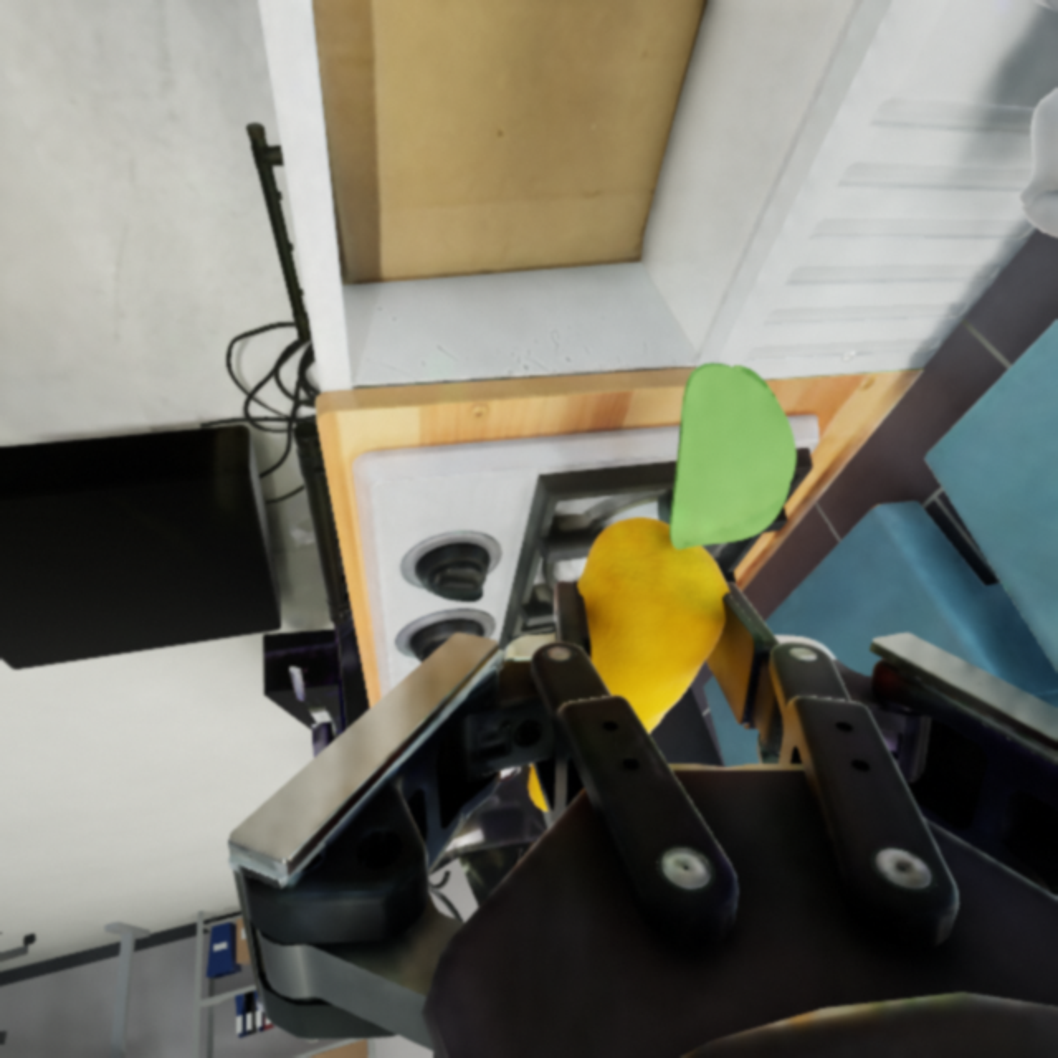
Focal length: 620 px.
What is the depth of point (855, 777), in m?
0.086
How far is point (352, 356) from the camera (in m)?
0.244
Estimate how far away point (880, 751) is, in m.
0.091
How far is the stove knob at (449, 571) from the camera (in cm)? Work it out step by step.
True span ≈ 3.5 cm
Opposite edges: (415, 571), (487, 571)
Apparent span = 487 - 415 = 72 px
Depth = focal length · true span / apparent span = 620 · 3.5 / 72 = 30.1 cm
